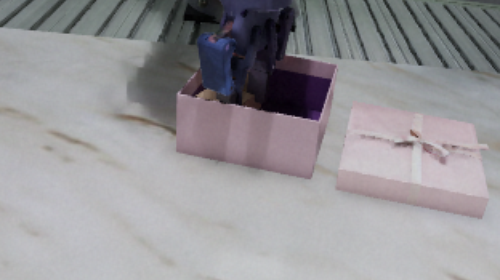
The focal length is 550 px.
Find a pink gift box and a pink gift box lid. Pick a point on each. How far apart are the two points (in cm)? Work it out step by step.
Pink gift box: pixel (241, 130), depth ~ 54.7 cm
Pink gift box lid: pixel (385, 159), depth ~ 56.8 cm
Offset across the image ~ 14.9 cm
Depth offset = 56.8 - 54.7 = 2.1 cm
Distance = sqrt(offset across the image**2 + depth offset**2) = sqrt(14.9**2 + 2.1**2) = 15.0 cm
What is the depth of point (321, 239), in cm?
48.8
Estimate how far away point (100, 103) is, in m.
0.634
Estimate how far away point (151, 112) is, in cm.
63.2
